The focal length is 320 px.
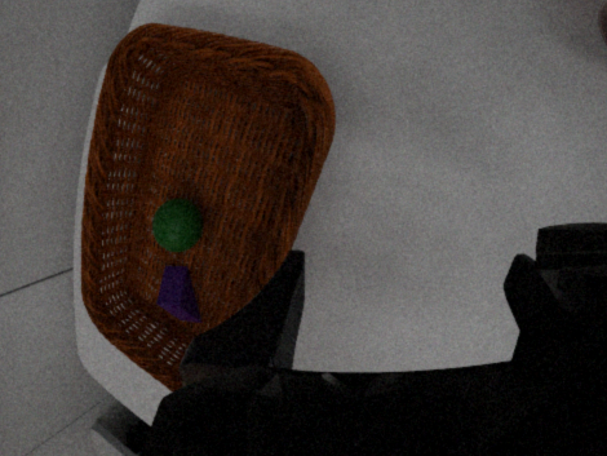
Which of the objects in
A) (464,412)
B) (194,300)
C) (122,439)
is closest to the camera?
(464,412)

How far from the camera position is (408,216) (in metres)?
0.22

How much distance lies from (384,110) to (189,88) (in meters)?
0.16

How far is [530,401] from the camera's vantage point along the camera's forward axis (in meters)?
0.02

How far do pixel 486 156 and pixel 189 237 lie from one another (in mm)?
222

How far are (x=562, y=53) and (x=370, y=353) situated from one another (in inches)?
11.09

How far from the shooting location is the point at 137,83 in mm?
216

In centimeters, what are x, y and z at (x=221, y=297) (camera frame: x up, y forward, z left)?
(-6.3, 27.6, 7.3)

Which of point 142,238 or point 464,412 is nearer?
point 464,412

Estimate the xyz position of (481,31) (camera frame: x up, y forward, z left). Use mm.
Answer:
(133, 166, -123)

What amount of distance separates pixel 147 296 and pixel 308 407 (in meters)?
0.34

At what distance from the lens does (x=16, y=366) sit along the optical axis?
31.2 cm

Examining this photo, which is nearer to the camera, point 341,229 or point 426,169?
point 426,169

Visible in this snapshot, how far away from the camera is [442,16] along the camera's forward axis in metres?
0.17

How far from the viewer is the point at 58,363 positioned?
406 millimetres

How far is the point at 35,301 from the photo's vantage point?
1.067 feet

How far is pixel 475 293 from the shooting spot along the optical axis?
0.21 meters
